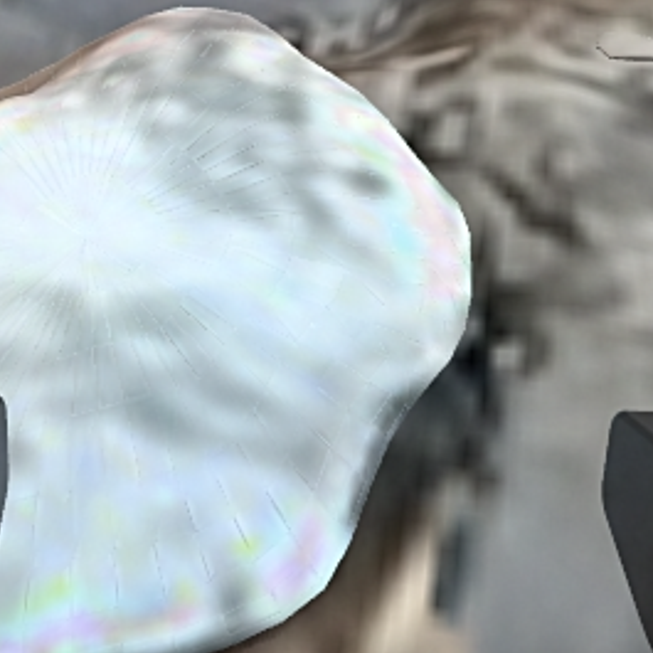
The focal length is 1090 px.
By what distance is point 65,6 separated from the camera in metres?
0.254

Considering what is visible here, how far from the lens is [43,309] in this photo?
15.5 cm

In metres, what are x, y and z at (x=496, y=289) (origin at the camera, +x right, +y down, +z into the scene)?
(0.029, -0.007, 0.196)

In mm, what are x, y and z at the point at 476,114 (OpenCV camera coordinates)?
(29, -42, 217)

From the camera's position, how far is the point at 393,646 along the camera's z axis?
160 mm

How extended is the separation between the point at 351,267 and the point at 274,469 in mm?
39

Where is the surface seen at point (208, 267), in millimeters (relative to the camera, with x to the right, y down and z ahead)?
(-18, -9, 165)

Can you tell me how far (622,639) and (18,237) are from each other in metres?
0.103

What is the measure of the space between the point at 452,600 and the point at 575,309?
5.5cm

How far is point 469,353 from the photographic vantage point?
18.9cm

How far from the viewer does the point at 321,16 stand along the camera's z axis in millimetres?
273

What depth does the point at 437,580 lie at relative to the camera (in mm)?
164

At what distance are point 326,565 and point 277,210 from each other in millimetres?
55

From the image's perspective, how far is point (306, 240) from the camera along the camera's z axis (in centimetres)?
17.6

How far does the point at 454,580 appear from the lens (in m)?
0.164

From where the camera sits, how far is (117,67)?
7.33 inches
